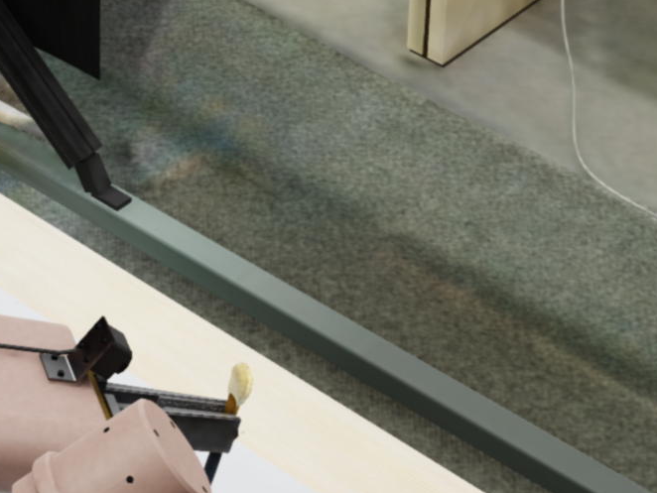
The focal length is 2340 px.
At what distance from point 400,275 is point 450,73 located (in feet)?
1.47

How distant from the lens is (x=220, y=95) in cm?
318.0

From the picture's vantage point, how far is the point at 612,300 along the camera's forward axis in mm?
2880

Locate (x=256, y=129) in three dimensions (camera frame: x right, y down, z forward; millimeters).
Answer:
(-96, -156, 3125)

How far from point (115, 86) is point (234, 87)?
0.16 m

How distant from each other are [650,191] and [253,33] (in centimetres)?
61.8

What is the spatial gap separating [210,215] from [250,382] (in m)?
1.55

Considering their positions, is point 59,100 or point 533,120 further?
point 533,120

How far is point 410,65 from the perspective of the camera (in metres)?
3.26

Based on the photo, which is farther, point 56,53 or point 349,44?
point 349,44

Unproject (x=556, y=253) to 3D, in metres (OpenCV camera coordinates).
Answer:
(0.286, 0.009, 2.945)

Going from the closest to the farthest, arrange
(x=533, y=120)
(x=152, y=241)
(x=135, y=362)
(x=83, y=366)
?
(x=83, y=366), (x=135, y=362), (x=152, y=241), (x=533, y=120)

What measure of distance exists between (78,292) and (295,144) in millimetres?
1183

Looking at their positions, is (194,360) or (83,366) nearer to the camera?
(83,366)

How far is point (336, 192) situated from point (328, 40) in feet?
1.17

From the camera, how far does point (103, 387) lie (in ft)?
4.68

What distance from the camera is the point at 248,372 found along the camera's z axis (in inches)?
56.78

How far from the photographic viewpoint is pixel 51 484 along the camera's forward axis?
1.09 m

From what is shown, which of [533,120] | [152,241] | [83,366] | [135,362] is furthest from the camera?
[533,120]

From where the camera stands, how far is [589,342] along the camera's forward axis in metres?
2.82

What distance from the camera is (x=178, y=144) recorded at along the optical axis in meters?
3.10

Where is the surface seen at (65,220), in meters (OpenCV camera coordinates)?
(-0.333, -0.033, 2.970)

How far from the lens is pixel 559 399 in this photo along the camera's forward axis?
2.74 metres
